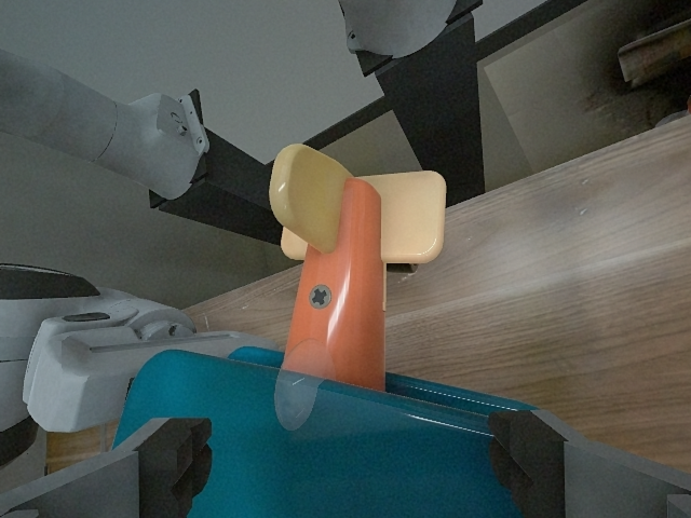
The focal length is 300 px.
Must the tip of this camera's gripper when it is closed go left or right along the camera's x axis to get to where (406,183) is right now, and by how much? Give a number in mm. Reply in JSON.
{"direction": "right", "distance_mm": 36}

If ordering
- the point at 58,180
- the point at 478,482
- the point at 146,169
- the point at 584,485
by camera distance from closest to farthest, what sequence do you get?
1. the point at 584,485
2. the point at 478,482
3. the point at 146,169
4. the point at 58,180

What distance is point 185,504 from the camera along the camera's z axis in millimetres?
69

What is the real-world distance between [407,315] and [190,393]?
25.8 centimetres

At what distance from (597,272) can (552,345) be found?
0.084 metres

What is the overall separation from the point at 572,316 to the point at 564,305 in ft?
0.040

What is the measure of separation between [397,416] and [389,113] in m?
1.493

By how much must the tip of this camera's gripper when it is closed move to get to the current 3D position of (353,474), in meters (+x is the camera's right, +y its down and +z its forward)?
(0.002, 0.035, 0.034)

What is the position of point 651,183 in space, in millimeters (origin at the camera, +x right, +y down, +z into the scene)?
(290, -71, 285)

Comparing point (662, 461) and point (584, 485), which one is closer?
point (584, 485)

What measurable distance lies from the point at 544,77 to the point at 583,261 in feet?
3.937

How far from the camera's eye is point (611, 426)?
272 mm

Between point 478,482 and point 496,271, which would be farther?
point 496,271

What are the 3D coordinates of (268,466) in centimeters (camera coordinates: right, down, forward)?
(-3.5, 9.3, 13.5)

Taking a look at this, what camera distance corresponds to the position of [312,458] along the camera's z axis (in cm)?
12.8

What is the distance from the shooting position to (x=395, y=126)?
1378 mm

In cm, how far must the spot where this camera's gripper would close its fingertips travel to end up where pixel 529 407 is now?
12.3

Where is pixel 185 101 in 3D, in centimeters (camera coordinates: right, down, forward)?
(-33.3, -32.6, 62.4)

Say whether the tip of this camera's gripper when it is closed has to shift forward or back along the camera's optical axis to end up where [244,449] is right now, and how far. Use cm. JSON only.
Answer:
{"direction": "forward", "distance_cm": 5.7}

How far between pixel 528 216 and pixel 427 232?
22.1 cm

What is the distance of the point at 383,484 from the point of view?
0.373ft

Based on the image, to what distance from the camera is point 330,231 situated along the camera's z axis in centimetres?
15.9

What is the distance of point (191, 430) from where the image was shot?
2.96 inches

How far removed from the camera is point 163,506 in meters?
0.066

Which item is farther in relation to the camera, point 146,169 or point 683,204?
point 146,169

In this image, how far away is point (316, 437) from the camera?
0.425 ft

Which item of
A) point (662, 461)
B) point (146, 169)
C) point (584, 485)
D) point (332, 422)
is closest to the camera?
point (584, 485)
